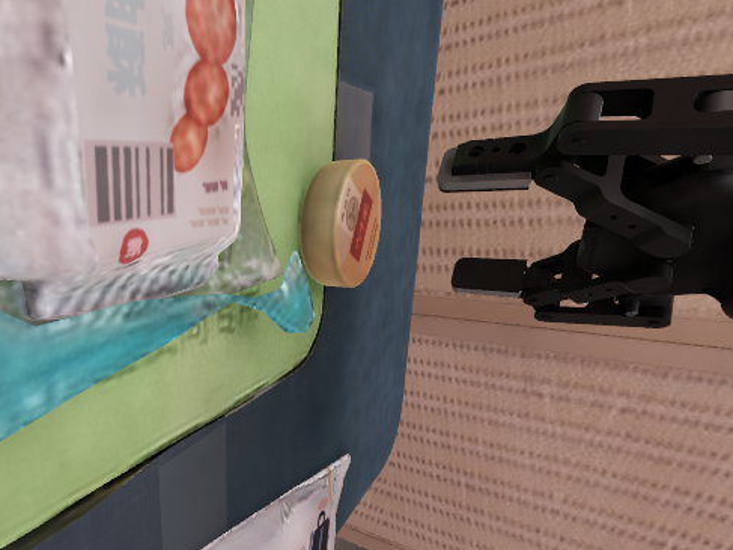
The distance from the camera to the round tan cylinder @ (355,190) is 29.9 centimeters.
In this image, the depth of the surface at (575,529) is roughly 80.8 centimeters.
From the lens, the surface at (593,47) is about 80.7 centimeters away.
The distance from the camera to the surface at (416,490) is 87.9 centimeters.
